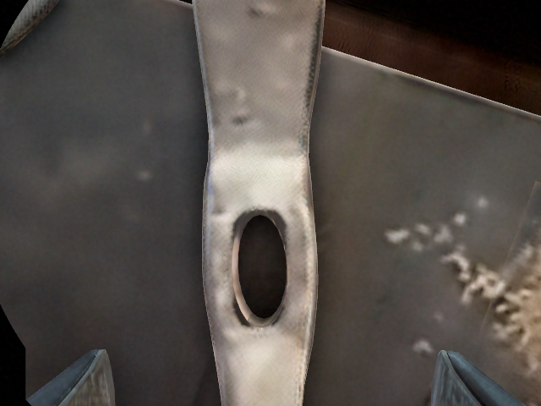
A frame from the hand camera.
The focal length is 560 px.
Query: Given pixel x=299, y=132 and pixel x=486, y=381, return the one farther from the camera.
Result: pixel x=299, y=132
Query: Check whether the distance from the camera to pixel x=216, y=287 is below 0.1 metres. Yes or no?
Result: no
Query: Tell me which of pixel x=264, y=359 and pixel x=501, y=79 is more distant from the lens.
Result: pixel x=501, y=79
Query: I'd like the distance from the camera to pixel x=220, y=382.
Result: 0.138 metres
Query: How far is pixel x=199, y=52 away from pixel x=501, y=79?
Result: 0.308 metres
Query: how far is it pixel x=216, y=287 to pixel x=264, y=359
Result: 0.022 metres
